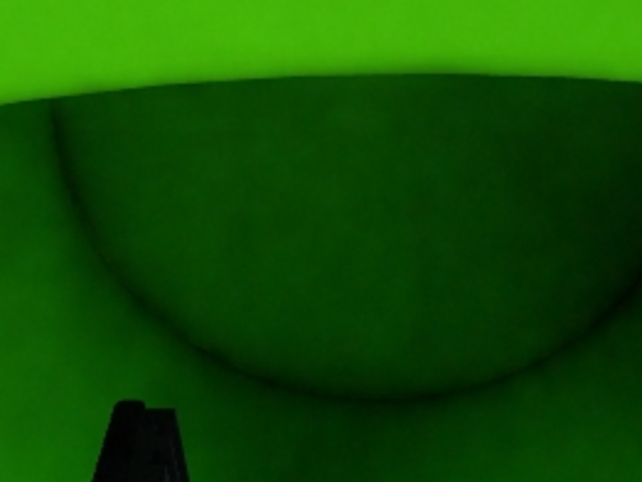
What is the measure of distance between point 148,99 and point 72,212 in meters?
0.053

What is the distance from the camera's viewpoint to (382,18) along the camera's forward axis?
50mm

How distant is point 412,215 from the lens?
412 mm

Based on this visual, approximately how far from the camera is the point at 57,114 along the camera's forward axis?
0.400 meters

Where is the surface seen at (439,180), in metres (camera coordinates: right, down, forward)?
(0.044, -0.022, 0.405)

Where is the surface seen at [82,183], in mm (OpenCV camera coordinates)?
(-88, -21, 412)

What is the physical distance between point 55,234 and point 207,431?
0.091m

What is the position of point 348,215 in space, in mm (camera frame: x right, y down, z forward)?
(10, -10, 414)

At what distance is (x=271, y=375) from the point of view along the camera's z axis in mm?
449

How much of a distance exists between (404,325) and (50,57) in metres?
0.389

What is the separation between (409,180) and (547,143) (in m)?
0.052

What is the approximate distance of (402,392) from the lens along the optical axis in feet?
1.477

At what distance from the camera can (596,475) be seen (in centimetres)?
37.1

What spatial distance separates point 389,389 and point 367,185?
93mm

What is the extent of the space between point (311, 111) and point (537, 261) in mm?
105

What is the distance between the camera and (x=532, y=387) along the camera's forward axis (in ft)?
1.407

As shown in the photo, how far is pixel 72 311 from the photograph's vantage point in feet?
1.278

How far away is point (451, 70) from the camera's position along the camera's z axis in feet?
0.168
